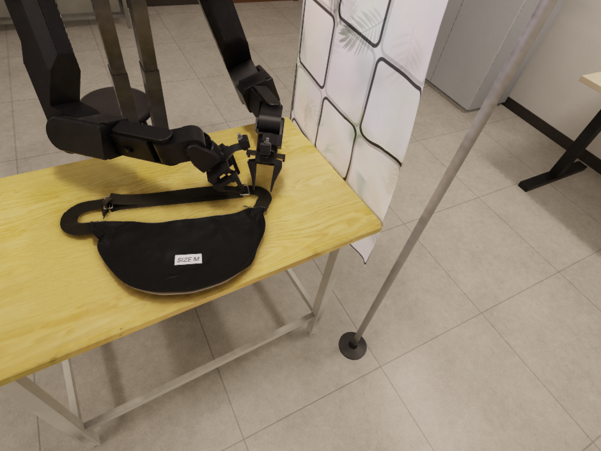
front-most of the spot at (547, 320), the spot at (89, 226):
the spot at (89, 226)
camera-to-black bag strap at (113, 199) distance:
936 mm
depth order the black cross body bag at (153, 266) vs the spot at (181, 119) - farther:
the spot at (181, 119)
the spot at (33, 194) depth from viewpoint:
937 mm
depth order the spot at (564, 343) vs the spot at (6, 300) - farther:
the spot at (564, 343)
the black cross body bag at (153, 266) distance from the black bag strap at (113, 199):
244 mm
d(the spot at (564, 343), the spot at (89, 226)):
1980 mm
